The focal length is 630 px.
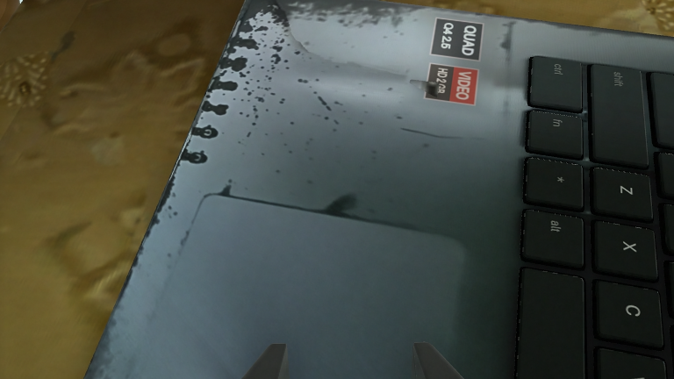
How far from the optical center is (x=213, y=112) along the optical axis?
0.194 m

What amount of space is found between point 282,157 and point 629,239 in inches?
3.83

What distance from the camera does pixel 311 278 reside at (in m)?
0.162

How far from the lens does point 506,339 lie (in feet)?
0.500

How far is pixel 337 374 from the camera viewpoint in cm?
14.8

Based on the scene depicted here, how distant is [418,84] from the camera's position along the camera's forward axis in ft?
0.653

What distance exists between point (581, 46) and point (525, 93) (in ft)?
0.098

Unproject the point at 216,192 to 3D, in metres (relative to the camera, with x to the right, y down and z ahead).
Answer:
(-0.034, 0.001, 0.177)

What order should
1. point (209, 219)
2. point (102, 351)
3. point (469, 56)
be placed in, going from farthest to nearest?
point (469, 56), point (209, 219), point (102, 351)

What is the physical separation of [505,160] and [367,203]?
0.043 meters

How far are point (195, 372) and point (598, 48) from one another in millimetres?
160

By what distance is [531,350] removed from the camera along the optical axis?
0.489ft

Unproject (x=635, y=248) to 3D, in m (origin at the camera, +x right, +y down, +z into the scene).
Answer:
(0.078, 0.015, 0.164)

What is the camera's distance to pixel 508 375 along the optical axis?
5.80 inches

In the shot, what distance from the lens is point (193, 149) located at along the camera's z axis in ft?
0.610

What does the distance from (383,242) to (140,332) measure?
66mm

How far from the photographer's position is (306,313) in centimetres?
15.7

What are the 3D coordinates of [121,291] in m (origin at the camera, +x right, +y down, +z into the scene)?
(-0.055, 0.026, 0.161)

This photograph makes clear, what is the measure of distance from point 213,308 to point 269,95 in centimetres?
7.2

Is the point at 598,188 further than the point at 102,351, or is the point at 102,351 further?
the point at 598,188

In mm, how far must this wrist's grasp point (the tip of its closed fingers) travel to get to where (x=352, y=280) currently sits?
48

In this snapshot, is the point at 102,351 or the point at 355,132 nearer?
the point at 102,351

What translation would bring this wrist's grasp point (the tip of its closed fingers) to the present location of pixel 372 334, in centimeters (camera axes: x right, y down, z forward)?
(0.6, 0.3, 3.9)

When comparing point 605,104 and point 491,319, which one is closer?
point 491,319

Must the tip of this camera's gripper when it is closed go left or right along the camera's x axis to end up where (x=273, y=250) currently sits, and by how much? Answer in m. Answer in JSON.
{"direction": "left", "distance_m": 0.019}

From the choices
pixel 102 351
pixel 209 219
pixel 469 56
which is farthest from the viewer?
pixel 469 56
